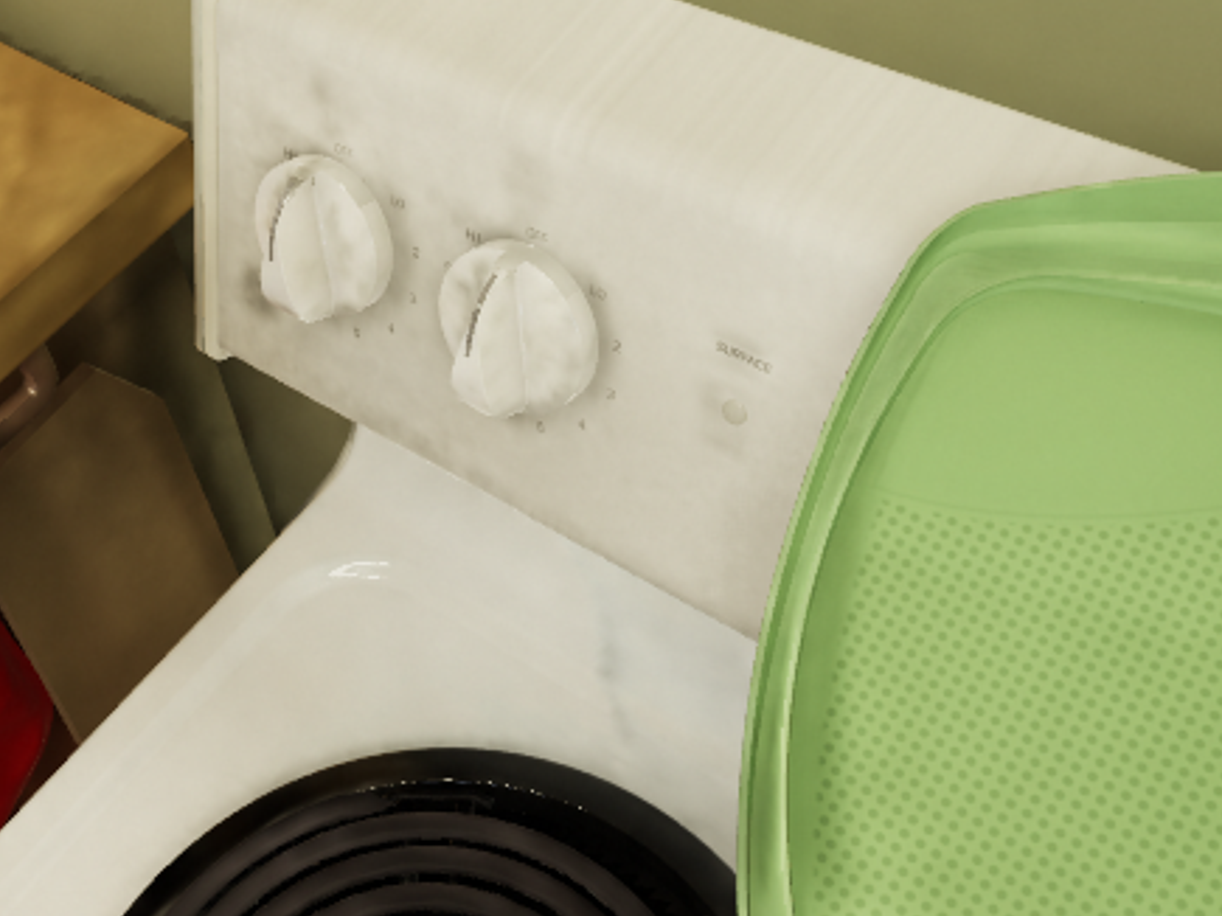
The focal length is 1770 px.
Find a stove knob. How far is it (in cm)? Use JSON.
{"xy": [318, 262], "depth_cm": 53.4}
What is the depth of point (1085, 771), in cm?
34.3
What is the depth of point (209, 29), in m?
0.548
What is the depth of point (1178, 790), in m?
0.337
